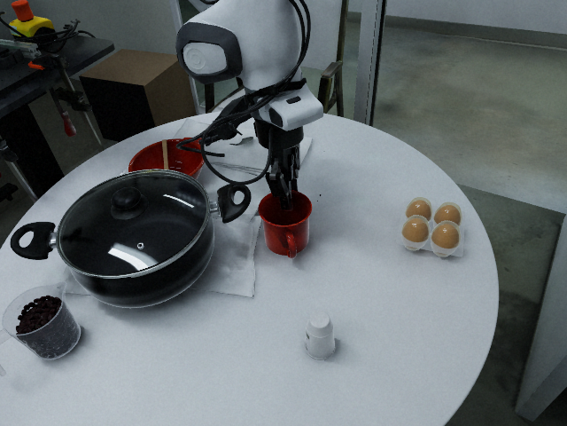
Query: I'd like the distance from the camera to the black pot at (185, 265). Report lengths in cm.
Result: 62.3
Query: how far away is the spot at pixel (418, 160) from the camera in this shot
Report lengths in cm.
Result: 90.3
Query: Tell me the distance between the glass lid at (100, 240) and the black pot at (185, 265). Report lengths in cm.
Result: 13.0
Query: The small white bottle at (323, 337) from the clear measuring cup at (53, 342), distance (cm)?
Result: 37.9
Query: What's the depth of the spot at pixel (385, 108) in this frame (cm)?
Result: 242.2
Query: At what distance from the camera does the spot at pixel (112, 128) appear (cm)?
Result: 226.0
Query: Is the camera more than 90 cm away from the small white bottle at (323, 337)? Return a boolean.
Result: false
